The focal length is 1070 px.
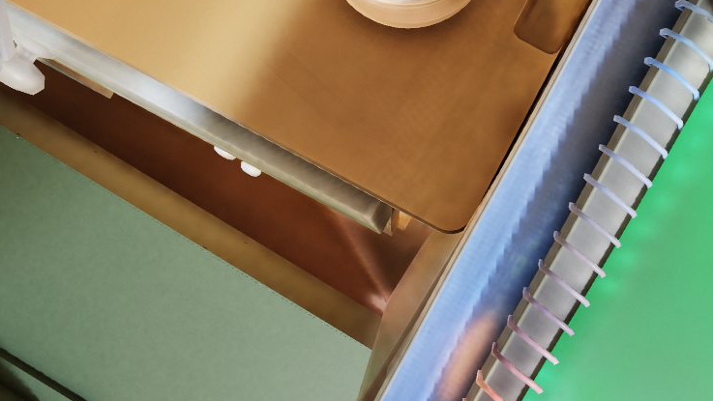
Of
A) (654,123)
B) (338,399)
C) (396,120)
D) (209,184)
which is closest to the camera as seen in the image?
(654,123)

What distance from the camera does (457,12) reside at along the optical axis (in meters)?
0.300

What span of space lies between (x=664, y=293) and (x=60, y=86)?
3.344 ft

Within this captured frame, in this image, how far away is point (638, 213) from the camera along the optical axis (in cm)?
19.8

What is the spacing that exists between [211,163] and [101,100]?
134 millimetres

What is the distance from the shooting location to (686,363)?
0.198 m

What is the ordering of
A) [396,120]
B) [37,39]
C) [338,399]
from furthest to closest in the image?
[338,399] > [37,39] > [396,120]

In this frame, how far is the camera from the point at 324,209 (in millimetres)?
1119

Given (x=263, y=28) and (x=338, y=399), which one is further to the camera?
(x=338, y=399)

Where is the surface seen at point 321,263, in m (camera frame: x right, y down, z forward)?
(-0.036, 0.066, 1.118)

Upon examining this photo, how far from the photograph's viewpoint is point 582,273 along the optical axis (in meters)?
0.200

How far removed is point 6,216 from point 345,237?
1.309ft

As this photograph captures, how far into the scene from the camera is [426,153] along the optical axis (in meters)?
0.306

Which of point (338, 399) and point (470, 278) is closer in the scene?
point (470, 278)

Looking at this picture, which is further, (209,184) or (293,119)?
(209,184)

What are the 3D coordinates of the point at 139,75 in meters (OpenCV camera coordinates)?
(-0.066, -0.038, 0.330)

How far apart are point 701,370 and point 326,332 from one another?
603mm

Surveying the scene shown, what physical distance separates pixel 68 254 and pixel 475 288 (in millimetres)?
639

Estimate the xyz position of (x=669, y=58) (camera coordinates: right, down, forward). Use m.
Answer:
(0.059, -0.027, 0.199)

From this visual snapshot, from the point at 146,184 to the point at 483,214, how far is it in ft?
2.649

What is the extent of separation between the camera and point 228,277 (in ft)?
2.613

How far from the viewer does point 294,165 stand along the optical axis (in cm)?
32.7

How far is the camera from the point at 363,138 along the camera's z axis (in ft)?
1.007
